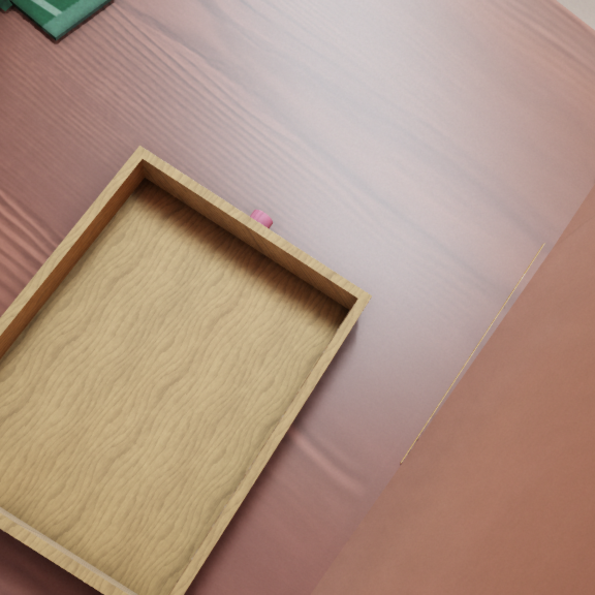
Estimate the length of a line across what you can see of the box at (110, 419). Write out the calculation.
Actual size ~ 27.7 cm
Edge pixels: (30, 547), (242, 211)
Apparent size = sqrt((242 - 30)**2 + (547 - 211)**2) = 397 px
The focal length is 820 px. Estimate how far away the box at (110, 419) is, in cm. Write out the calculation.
Distance = focal length * actual size / apparent size = 820 * 27.7 / 397 = 57.2 cm
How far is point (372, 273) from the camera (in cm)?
67.4
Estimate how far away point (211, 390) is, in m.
0.62
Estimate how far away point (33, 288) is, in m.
0.58
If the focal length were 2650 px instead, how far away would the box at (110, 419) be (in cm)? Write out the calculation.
Distance = focal length * actual size / apparent size = 2650 * 27.7 / 397 = 184.9 cm
